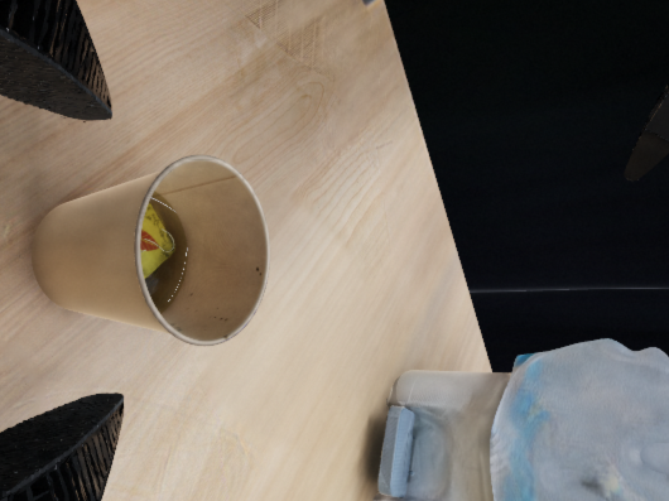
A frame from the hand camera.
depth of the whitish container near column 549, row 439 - 43 centimetres
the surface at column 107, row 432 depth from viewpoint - 17 centimetres
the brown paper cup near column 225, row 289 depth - 27 centimetres
